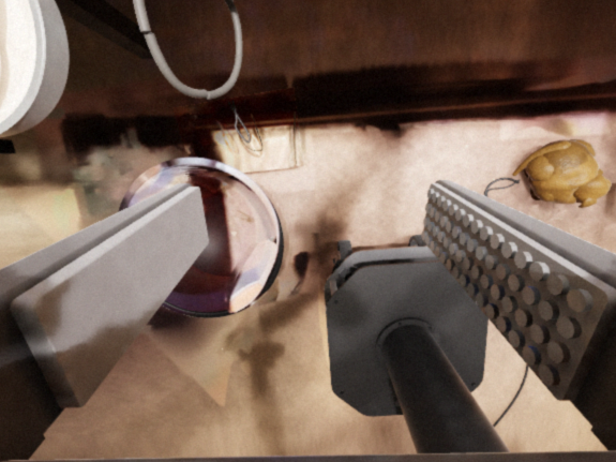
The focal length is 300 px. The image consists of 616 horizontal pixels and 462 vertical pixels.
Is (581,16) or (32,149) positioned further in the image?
(32,149)

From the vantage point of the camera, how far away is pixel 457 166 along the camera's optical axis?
1123 mm

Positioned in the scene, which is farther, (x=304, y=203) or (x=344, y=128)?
(x=304, y=203)

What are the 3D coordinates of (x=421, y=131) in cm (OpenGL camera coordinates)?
(42.5, 37.0, -109.5)

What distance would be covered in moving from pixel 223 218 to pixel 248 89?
0.48 meters

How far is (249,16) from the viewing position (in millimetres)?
1019

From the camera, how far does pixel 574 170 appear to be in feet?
3.14

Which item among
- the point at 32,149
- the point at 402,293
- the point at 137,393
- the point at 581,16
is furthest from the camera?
the point at 137,393

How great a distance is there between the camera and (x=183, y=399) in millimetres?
1406

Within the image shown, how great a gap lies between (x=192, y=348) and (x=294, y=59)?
1.26 meters

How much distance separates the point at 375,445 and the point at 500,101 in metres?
1.63

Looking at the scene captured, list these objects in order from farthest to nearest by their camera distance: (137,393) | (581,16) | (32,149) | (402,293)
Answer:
(137,393) > (32,149) > (581,16) > (402,293)

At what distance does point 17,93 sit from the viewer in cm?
24.8

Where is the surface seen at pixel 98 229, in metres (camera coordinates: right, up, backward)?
(-0.042, 0.000, -0.060)

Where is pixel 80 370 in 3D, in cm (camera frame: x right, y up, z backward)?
(-3.5, -2.2, -4.6)

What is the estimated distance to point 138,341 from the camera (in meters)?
1.33

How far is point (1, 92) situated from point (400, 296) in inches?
32.53

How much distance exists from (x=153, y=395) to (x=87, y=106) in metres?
1.27

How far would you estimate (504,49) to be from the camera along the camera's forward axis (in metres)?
1.02

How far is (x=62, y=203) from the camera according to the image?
1188 mm

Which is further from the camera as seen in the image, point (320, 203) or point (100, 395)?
point (100, 395)

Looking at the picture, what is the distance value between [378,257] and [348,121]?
0.52 metres

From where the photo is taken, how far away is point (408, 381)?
2.171 ft
